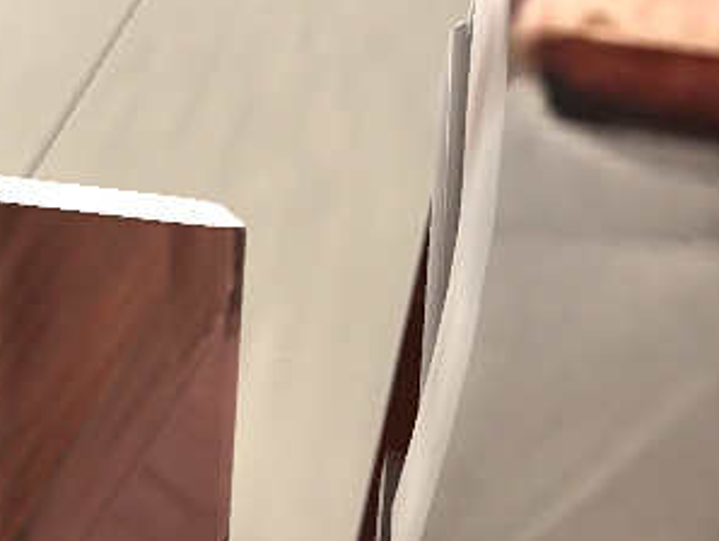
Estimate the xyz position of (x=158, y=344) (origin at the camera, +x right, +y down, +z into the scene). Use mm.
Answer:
(-46, 17, 229)

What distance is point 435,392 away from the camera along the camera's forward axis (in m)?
0.158

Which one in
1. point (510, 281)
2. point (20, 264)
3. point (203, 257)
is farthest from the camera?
point (20, 264)

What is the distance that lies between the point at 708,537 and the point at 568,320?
0.142ft

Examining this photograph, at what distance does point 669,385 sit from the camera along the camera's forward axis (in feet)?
0.464

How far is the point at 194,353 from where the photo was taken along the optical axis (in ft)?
0.744

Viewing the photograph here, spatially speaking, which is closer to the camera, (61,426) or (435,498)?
(435,498)

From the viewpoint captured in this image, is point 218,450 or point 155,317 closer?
point 155,317

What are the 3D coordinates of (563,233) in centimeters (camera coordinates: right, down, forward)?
(2.6, -0.5, 13.6)

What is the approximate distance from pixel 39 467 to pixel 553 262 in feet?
0.624

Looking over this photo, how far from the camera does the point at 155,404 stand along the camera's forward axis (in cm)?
24.1

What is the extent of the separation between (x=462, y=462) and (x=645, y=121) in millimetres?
53

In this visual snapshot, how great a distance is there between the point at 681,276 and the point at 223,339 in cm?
11.4

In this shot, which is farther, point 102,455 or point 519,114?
point 102,455

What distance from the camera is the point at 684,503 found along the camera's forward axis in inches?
5.92

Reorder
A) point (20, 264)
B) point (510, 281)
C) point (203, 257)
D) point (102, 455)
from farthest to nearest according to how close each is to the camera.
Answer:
point (102, 455)
point (20, 264)
point (203, 257)
point (510, 281)

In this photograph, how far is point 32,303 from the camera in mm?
239

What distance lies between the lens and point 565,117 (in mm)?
139

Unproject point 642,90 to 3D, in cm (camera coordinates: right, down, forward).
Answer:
(3.7, -2.3, 14.1)

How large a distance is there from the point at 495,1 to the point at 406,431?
57.7 centimetres

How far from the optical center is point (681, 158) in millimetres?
139

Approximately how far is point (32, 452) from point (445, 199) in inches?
8.57

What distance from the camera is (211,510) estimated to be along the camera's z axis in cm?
26.1
